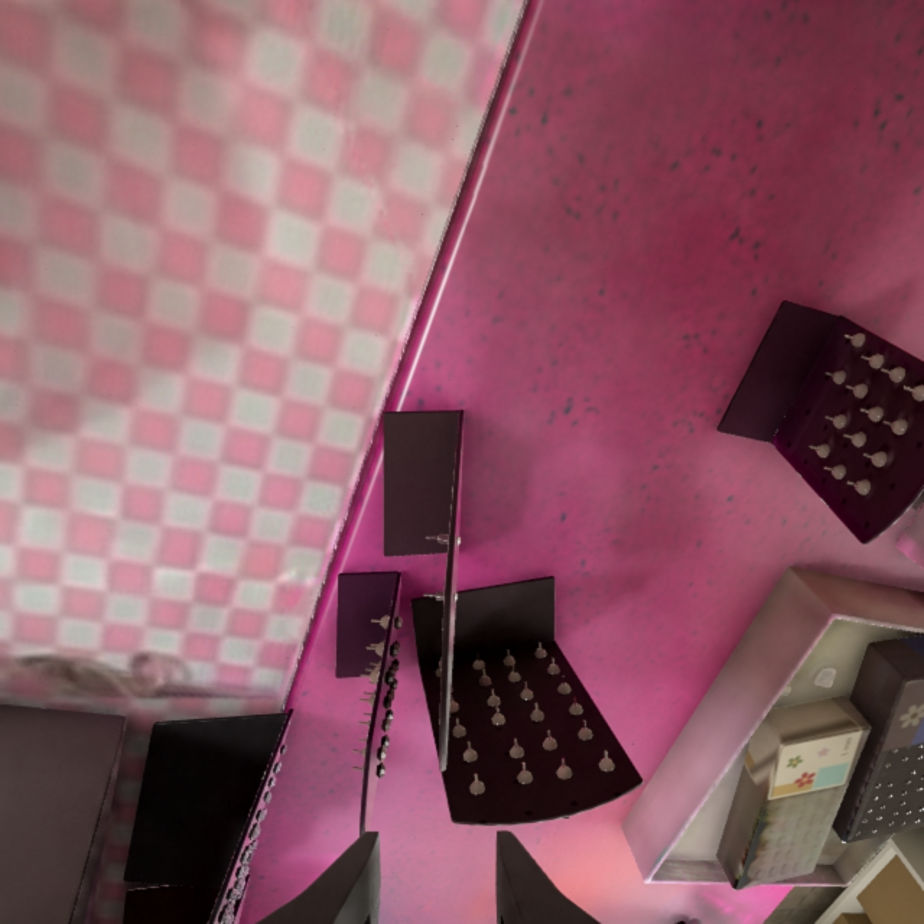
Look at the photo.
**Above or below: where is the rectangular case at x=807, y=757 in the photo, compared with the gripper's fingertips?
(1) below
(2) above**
2

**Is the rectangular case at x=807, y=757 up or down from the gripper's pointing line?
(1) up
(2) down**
2

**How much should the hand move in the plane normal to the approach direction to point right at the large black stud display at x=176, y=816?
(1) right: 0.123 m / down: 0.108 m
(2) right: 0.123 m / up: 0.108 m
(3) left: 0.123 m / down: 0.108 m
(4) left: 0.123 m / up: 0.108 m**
3

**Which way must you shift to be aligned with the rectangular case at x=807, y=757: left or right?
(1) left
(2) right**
2

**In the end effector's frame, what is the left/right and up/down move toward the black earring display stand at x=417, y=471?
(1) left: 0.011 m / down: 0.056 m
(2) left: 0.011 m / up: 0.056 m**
2

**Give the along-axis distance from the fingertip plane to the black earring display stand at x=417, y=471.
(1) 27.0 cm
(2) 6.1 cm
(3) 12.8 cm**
3

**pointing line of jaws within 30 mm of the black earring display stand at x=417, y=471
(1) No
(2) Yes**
1

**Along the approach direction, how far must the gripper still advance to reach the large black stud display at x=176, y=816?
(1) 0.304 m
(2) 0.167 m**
2

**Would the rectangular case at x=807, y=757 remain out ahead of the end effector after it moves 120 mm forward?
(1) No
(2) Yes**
2

